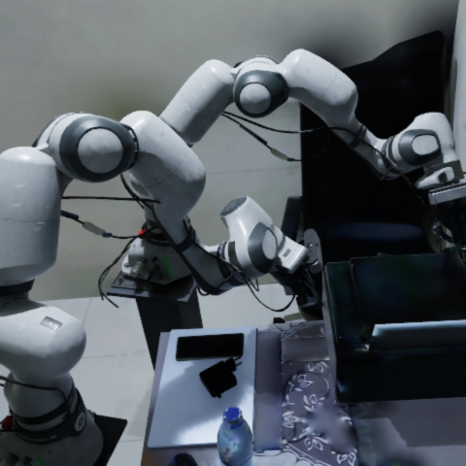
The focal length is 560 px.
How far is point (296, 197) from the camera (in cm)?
200.4
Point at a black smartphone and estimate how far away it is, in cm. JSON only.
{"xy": [215, 346], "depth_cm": 133.2}
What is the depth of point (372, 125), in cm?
199.9
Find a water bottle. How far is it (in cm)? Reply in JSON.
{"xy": [230, 449], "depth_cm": 93.1}
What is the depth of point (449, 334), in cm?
106.2
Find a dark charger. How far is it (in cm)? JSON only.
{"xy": [222, 382], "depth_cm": 121.3}
